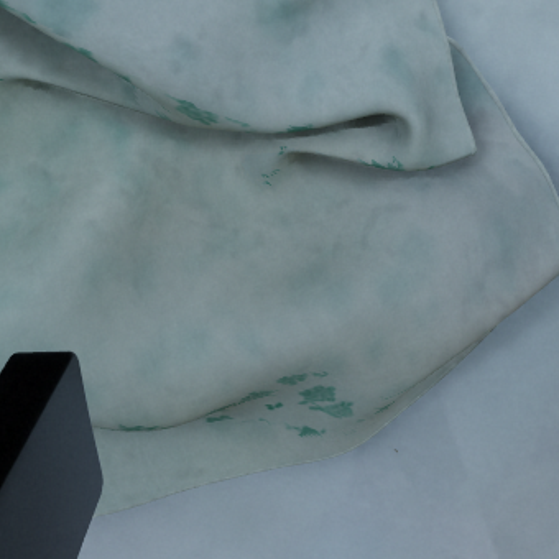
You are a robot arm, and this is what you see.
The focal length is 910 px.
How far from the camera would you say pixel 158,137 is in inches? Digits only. 10.7
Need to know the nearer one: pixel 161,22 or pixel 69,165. pixel 161,22
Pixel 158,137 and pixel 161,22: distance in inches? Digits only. 1.8
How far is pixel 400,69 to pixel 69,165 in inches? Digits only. 4.0
